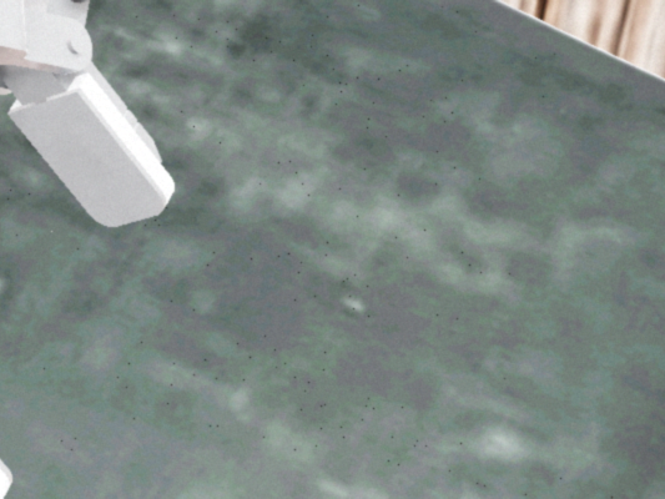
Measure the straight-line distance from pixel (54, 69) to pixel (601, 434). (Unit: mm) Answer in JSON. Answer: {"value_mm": 366}
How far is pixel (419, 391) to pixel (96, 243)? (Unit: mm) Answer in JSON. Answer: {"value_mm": 122}
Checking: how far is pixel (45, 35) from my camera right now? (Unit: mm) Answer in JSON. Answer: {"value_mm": 674}
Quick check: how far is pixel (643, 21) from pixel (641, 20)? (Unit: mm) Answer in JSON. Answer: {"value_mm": 1}
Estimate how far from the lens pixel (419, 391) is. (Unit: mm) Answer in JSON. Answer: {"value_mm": 1002}
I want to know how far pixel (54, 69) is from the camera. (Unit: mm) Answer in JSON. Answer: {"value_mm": 678}
